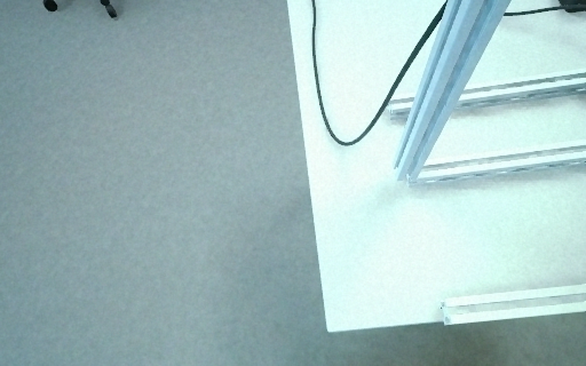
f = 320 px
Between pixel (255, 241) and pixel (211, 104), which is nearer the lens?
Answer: pixel (255, 241)
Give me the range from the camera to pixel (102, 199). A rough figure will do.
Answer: 113 cm
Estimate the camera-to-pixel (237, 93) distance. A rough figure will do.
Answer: 127 cm
